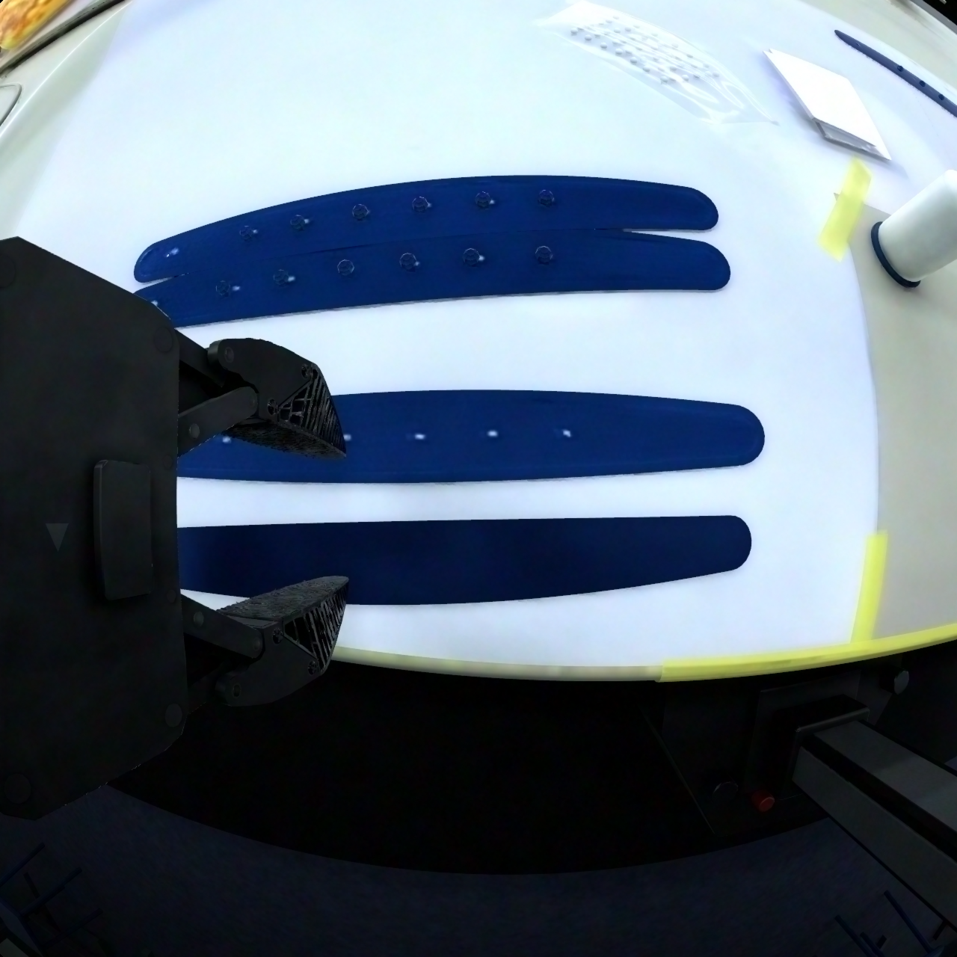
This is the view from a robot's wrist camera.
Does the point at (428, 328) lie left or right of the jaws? right
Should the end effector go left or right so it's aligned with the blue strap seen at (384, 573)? right
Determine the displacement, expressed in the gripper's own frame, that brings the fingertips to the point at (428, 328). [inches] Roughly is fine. right by 1, then up by 4, then forward by 1
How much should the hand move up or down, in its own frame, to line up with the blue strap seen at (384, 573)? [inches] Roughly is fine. down by 1
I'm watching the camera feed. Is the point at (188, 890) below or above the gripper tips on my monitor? Below
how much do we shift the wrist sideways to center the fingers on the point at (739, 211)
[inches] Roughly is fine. right by 9
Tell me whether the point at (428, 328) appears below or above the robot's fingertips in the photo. Above
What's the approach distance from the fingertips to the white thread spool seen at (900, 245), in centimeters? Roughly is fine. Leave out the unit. 5
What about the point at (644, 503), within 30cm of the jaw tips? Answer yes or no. Yes
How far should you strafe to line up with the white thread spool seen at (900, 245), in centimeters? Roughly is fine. right by 35
